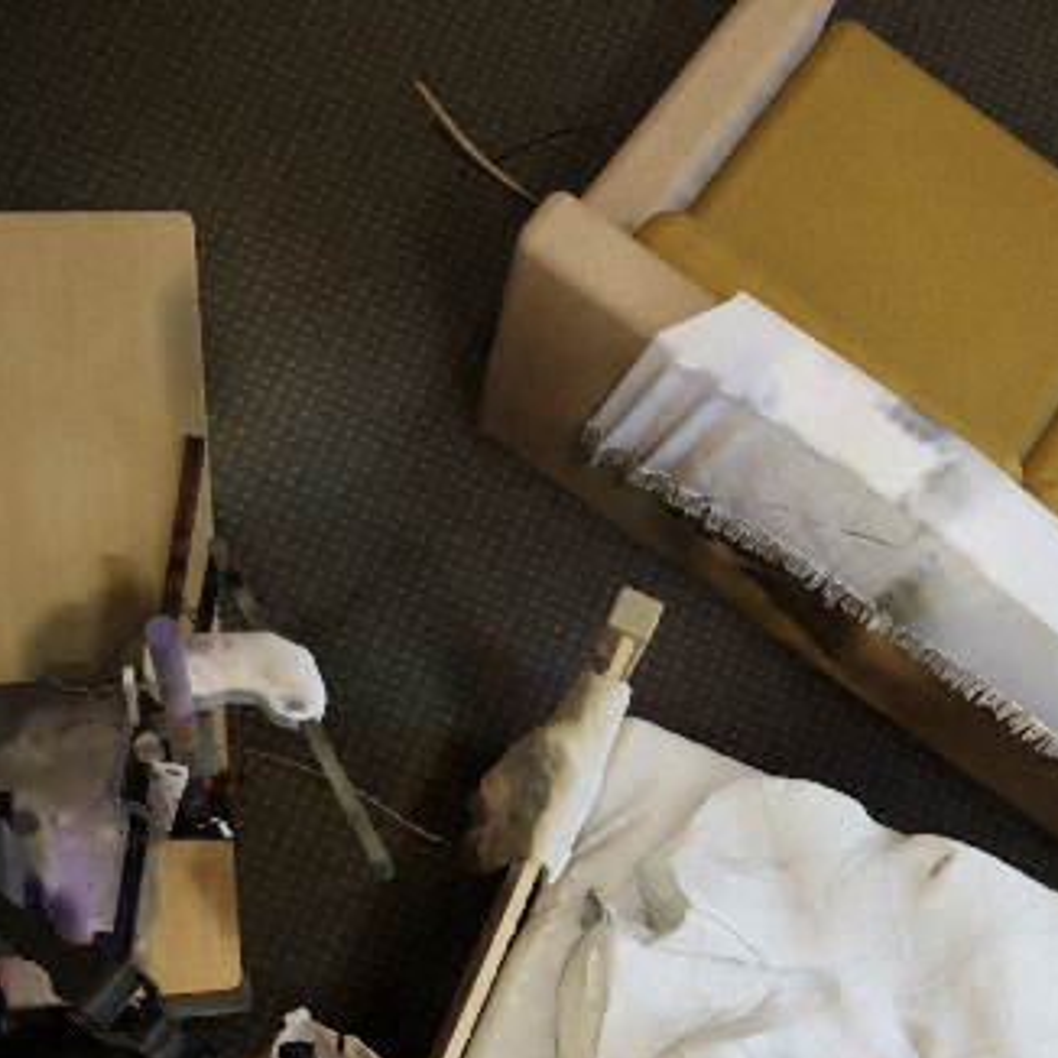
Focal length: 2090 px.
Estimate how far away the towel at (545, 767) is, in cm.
290.2
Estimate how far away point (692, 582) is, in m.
3.805
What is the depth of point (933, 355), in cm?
350.1
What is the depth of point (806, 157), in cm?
353.1
